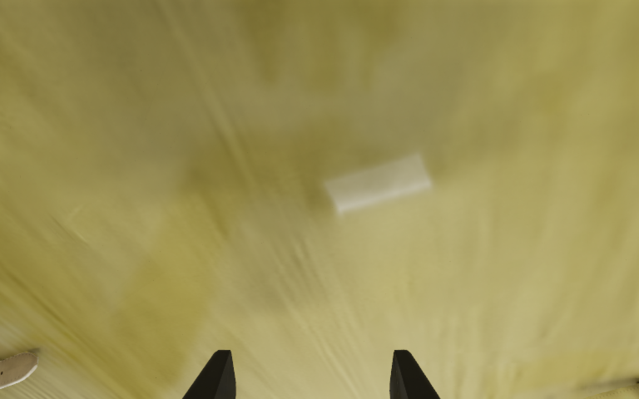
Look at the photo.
The white watch seen at (x=13, y=368) is how far from the camera (mm)?
=> approx. 230 mm
Any idea how far the white watch seen at (x=13, y=368) is from the spot at pixel (x=601, y=203) (mm)?
=> approx. 254 mm
camera to the spot at pixel (x=49, y=65) distance pls
Report lengths in mm.
=> approx. 123 mm
